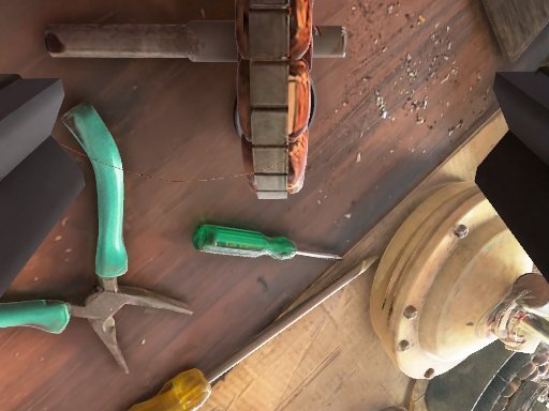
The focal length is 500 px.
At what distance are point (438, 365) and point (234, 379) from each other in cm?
18.7

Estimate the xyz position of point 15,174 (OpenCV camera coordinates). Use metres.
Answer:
(-0.042, -0.005, 0.082)

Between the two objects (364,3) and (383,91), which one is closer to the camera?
(364,3)

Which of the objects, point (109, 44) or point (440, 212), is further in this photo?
point (440, 212)

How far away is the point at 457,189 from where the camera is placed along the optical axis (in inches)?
15.85

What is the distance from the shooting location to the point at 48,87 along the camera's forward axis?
85mm

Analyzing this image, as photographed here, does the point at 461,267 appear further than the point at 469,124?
No

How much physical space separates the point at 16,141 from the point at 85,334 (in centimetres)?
23.7

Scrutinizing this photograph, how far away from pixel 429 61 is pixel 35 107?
0.317 meters

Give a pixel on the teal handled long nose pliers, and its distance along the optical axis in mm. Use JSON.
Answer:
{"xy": [107, 269], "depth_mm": 263}

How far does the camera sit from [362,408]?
50.0cm

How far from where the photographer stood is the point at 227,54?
0.205m

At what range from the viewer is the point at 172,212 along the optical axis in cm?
28.5

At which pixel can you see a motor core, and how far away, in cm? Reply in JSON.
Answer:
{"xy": [271, 78], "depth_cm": 15.1}

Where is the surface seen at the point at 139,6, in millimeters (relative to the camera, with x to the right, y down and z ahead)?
(-61, -91, 230)

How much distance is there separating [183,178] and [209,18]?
0.085 meters

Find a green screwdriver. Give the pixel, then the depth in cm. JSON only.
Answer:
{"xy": [241, 241], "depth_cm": 30.4}

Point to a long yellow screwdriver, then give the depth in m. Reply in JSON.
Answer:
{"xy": [188, 394], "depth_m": 0.324}

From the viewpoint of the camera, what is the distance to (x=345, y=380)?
1.507 feet

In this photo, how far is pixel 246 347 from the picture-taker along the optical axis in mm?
348

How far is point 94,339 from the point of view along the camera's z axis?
0.961 feet
